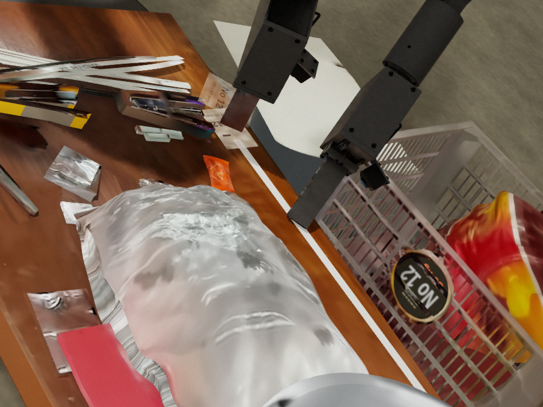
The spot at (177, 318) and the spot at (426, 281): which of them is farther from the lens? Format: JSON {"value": "spot at (426, 281)"}
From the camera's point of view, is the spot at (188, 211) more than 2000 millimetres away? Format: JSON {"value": false}
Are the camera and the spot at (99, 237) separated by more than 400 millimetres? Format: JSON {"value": true}
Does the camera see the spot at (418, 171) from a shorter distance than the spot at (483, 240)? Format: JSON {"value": false}
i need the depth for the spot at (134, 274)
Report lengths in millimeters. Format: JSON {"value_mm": 868}
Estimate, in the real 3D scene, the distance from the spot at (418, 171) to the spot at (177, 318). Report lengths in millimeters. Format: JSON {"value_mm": 928}
